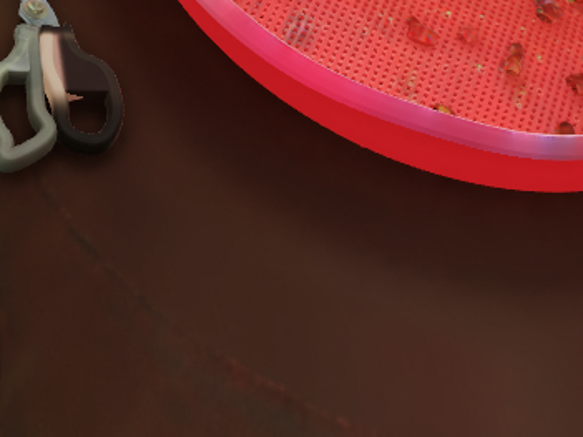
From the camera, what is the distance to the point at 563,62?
83.6 cm

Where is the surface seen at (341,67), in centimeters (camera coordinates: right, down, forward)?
(3.2, -9.9, 77.7)

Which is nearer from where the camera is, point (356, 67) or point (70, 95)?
point (70, 95)

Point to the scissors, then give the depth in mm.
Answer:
[45,67], 697 mm

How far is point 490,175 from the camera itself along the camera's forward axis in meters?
0.726

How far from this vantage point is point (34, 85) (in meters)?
0.687

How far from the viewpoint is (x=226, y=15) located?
0.689 m

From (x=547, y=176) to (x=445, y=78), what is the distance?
10.6 centimetres

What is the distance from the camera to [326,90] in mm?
681

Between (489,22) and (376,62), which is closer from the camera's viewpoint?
(376,62)

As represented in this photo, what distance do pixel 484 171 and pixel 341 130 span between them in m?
0.090

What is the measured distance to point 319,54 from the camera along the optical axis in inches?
30.67

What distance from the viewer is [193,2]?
2.396 feet

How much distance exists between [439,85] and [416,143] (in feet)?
0.311

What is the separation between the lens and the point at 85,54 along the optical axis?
0.713 m

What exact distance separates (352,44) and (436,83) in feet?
0.200

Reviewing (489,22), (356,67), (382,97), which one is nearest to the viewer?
(382,97)

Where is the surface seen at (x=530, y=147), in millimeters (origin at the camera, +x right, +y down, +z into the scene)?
(138, -41, 693)
